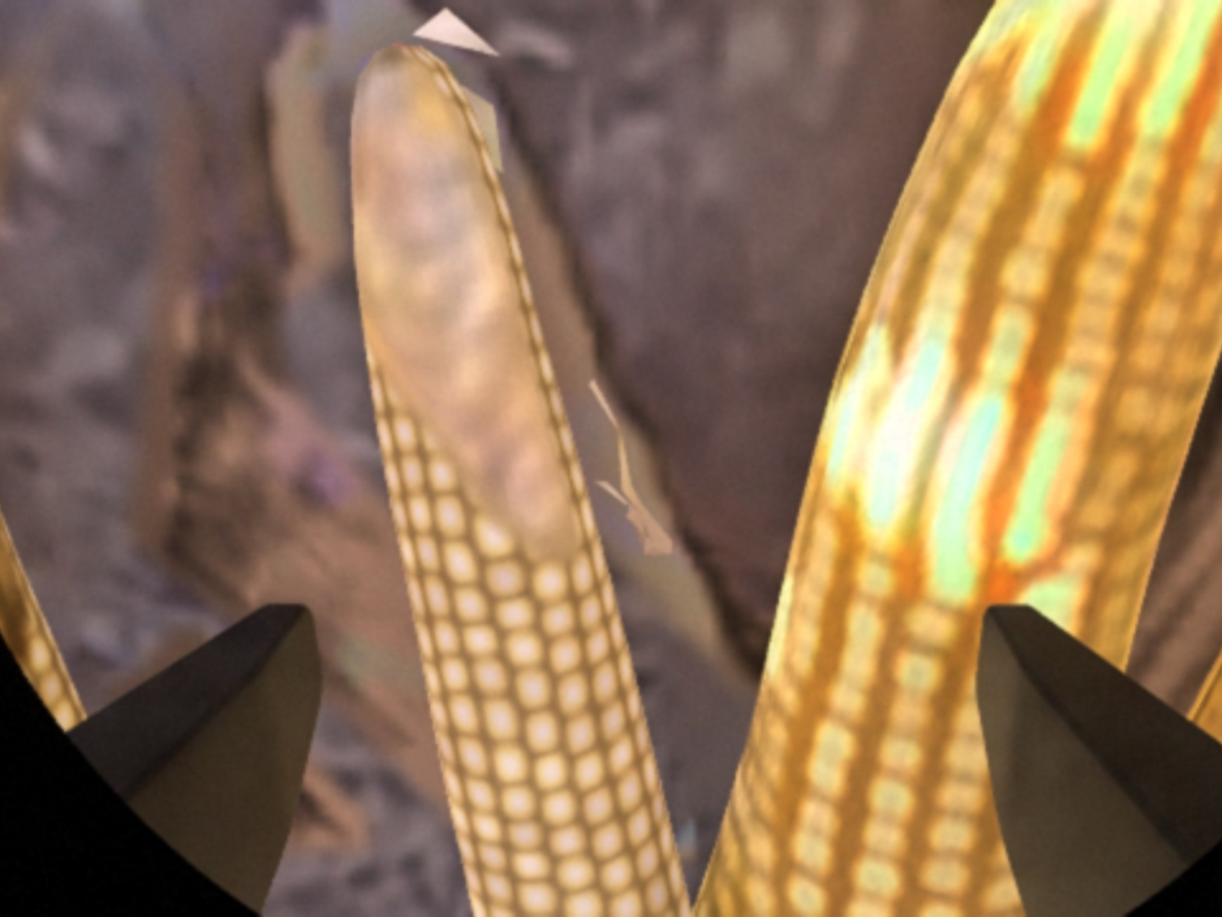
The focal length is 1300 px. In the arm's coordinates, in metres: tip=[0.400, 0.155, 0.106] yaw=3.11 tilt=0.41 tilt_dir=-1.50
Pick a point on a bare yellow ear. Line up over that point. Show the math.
Bare yellow ear: at (500, 526)
Spot straight below the gripper: (692, 534)
Gap right in the picture ≈ -0.027 m
Gap up in the picture ≈ 0.004 m
Picture right, in the arm's axes = (cos(yaw), sin(yaw)) = (cos(3.11), sin(3.11)) = (-1.000, 0.032)
Picture up, in the arm's axes = (-sin(yaw), cos(yaw)) = (-0.032, -1.000)
Move = gap right × picture right + gap up × picture up = -0.027 × (-1.000, 0.032) + 0.004 × (-0.032, -1.000) = (0.027, -0.005) m
New position = tip + move = (0.400, 0.155) + (0.027, -0.005) = (0.427, 0.150) m
Distance to move = √(0.027² + (-0.005)²) = 0.027 m
Lined up before moving (within 0.02 m)? 0.027 ≥ 0.02, so no
